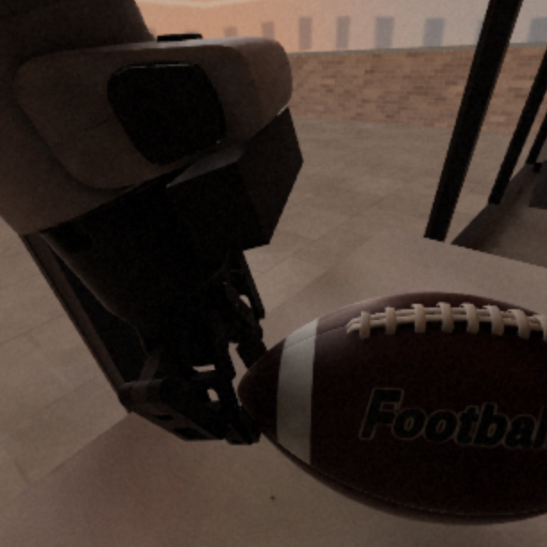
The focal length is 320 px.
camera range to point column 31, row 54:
0.106 m
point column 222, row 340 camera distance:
0.179 m
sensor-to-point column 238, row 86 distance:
0.100 m
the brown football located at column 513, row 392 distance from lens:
0.131 m
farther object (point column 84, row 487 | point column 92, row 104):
point column 84, row 487
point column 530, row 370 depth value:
0.136 m
